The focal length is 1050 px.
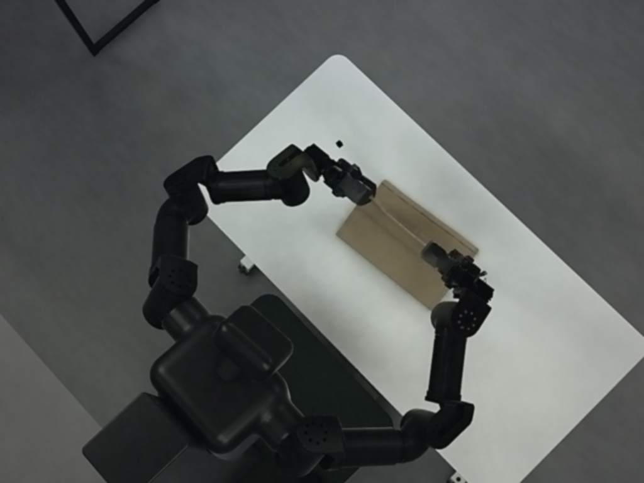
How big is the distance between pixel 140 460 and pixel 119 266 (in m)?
1.684

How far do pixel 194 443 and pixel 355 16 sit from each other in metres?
2.167

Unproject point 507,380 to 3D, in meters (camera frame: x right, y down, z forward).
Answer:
(0.488, 0.365, 2.774)

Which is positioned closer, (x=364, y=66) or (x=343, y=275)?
(x=343, y=275)

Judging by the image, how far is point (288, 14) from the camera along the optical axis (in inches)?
154.47

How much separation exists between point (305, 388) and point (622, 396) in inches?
42.76

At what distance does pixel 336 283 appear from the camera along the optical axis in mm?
2864

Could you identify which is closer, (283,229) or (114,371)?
(283,229)

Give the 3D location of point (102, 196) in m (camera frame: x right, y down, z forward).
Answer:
(-0.794, -0.163, 3.805)

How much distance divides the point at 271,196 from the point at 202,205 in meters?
0.176

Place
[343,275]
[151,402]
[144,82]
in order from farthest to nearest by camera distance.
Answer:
[144,82] > [343,275] > [151,402]

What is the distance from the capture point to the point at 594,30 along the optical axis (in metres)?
3.825

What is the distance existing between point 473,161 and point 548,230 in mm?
359

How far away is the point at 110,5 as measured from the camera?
3982 millimetres

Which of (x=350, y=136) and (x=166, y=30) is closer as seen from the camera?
(x=350, y=136)

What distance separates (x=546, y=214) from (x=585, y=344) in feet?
3.199

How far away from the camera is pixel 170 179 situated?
2.509 m

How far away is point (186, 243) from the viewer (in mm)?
2452

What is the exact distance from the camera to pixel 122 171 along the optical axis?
12.541ft

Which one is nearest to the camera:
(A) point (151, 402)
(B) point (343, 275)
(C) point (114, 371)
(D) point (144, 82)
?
(A) point (151, 402)

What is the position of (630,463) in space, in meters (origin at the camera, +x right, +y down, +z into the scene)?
(1.014, 0.729, 3.462)

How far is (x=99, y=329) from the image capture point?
145.29 inches

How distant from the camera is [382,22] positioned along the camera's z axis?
3890 mm
